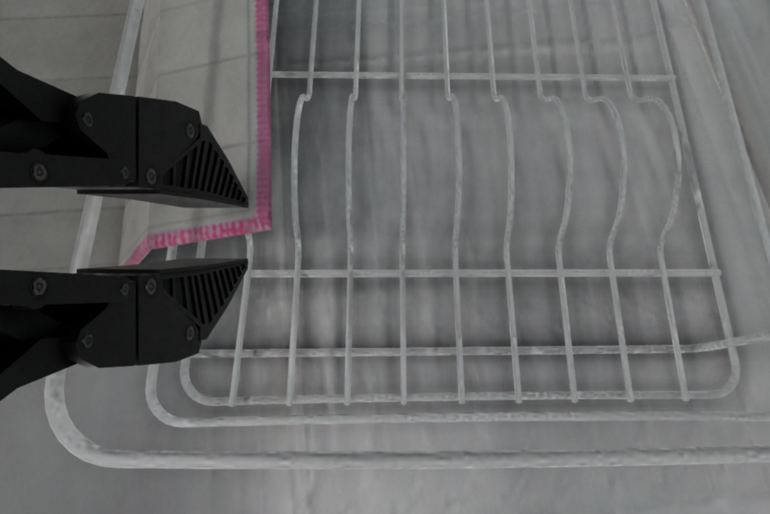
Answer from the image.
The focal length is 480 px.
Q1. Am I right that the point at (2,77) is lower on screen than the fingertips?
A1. No.

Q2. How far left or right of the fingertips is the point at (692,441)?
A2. Looks like 226 millimeters right.

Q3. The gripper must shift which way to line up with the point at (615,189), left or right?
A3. The answer is right.

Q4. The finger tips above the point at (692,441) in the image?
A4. Yes.

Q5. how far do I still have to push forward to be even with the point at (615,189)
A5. 103 millimeters in the pointing direction.

